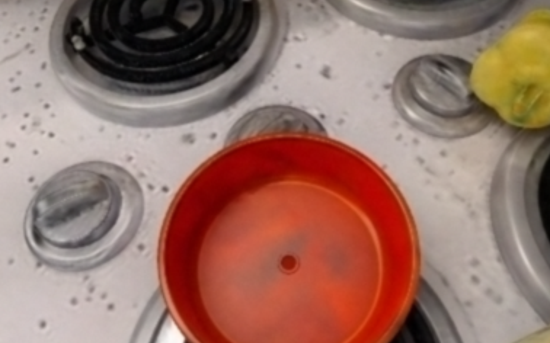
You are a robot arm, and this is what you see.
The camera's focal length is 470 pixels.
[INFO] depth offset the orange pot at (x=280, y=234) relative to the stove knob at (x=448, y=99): -1.6 in.
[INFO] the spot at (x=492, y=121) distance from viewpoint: 9.5 in.
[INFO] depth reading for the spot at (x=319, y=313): 7.0 in.
